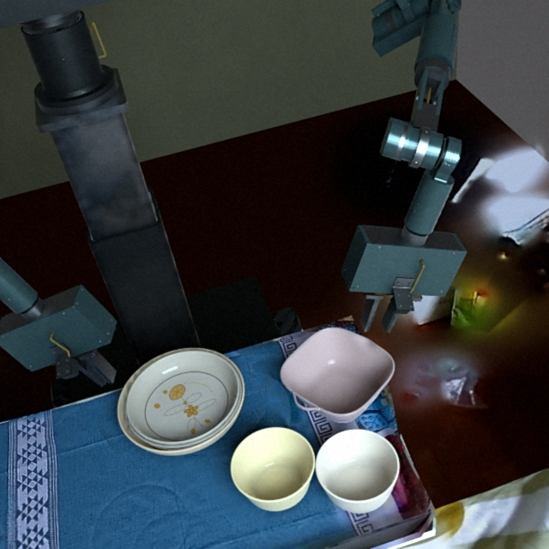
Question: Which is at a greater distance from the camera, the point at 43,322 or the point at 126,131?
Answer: the point at 126,131

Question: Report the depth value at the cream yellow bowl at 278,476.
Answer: 99.9 centimeters

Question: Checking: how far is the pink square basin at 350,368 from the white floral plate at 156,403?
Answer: 32.1 centimeters

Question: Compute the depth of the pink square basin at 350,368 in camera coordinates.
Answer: 112.9 centimeters

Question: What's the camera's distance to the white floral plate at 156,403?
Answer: 111.7 centimeters

